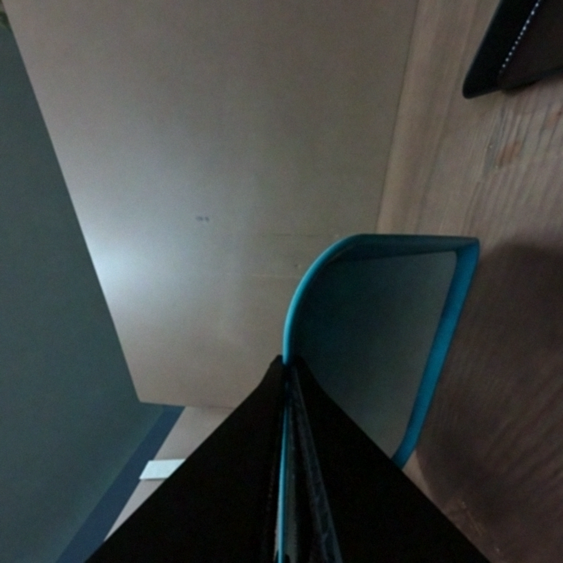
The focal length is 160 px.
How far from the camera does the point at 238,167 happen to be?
0.454 metres

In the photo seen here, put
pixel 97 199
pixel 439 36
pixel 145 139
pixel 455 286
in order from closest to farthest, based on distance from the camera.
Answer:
pixel 455 286 < pixel 439 36 < pixel 145 139 < pixel 97 199

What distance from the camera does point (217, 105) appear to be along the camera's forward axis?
0.415 m

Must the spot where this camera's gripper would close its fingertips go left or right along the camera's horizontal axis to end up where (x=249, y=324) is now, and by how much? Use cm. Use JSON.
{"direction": "left", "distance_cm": 12.2}

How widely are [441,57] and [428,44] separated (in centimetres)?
7.3

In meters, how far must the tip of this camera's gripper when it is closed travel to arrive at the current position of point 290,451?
0.090

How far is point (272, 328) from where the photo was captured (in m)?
0.607

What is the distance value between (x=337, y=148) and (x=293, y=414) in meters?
0.561

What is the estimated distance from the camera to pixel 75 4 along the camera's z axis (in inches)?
14.67

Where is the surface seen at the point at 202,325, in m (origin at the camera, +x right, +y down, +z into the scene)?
(-0.302, 0.169, 0.622)

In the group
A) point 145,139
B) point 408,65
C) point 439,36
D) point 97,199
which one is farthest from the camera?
point 97,199

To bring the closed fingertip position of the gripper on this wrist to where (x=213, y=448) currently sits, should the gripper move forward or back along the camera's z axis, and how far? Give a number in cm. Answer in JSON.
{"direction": "back", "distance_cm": 5.7}

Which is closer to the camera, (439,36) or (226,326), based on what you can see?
(439,36)

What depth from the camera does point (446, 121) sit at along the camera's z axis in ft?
0.885

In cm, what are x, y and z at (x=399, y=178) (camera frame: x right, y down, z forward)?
(27.9, -24.4, 38.5)

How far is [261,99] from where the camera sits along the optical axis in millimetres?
406

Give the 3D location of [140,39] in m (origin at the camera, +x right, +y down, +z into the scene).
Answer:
(-0.334, -0.573, 0.385)

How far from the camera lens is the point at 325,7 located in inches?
13.84

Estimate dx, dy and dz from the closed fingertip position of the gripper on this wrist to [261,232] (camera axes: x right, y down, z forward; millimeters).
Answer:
(-66, -199, 413)

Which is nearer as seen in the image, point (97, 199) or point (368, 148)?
point (368, 148)

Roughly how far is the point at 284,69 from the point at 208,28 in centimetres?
19.1

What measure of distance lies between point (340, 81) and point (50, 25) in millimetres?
701

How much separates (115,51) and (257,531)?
0.804m

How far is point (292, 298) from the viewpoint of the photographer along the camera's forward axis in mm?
565

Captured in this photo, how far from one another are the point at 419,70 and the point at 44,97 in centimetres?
91.7

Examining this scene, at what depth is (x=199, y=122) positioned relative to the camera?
0.429 meters

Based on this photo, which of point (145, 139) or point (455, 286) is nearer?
point (455, 286)
